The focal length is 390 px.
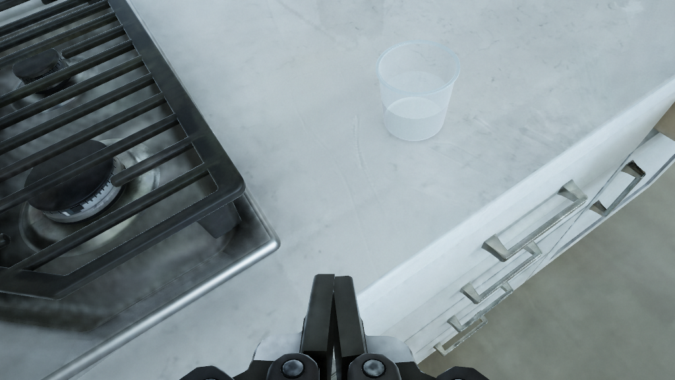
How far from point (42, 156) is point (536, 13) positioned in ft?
1.718

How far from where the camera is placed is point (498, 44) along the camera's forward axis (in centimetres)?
42.4

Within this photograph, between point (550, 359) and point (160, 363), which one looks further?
point (550, 359)

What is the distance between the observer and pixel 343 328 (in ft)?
0.349

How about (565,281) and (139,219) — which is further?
(565,281)

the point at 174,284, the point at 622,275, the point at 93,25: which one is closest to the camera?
the point at 174,284

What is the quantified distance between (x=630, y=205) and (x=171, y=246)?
1.496m

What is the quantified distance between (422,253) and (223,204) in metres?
0.157

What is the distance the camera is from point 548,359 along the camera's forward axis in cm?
108.6

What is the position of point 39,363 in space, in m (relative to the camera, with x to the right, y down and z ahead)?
(-0.211, 0.122, 0.275)

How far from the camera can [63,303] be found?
0.328 m

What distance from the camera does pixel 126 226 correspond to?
0.363 meters

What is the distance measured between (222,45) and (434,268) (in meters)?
0.361

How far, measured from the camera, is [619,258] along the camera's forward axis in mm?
1221

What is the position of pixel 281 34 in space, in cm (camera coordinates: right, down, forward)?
(-6.8, -19.0, 47.5)

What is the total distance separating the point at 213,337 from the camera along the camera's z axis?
281 mm

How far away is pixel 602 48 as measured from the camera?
1.324 ft
